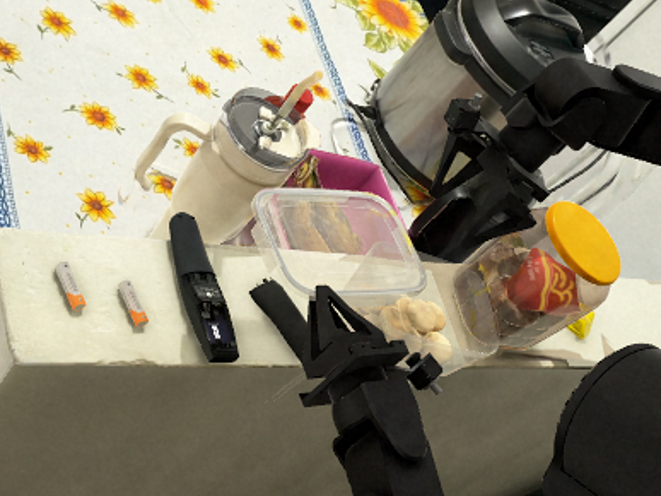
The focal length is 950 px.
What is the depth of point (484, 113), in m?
1.501
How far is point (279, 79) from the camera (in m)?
1.564
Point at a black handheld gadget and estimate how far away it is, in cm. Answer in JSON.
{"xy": [185, 236], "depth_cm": 103.5}
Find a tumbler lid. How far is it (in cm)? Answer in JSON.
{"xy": [296, 142], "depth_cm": 108.7}
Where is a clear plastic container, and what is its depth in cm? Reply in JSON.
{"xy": [296, 242], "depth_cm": 93.9}
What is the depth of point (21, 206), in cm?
115.4
